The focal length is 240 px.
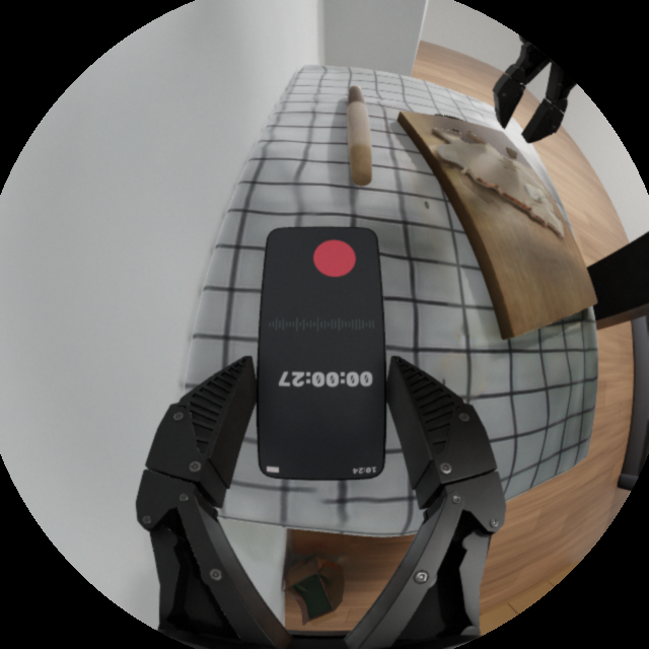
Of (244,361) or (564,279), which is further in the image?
(564,279)

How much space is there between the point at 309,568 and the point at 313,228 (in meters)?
1.173

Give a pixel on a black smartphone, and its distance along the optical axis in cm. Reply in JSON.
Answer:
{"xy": [296, 415], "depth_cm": 12.7}

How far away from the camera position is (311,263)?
145 millimetres

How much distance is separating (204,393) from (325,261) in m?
0.102

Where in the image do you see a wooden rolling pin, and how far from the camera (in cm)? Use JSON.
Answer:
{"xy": [358, 162], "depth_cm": 18.1}

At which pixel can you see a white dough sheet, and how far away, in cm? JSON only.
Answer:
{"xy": [508, 171], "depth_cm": 18.8}

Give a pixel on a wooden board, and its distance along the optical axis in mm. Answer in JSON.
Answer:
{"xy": [529, 251], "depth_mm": 171}

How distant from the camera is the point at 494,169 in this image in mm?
187

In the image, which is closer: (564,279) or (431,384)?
(431,384)

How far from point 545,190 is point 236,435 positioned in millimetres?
424

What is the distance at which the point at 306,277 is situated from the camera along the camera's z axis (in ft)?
0.470

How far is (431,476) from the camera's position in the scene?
0.066 metres

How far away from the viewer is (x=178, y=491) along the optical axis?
0.175 ft

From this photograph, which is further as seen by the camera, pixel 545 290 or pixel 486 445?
pixel 545 290

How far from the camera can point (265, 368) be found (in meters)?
0.132

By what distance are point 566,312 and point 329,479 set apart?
26.9cm

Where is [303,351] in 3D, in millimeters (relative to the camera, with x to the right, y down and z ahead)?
(-12, 15, 134)

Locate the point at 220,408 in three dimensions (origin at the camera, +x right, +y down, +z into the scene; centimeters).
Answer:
(-4.4, 3.5, 9.1)

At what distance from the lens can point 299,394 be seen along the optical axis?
0.129 metres

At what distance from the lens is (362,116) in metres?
0.196
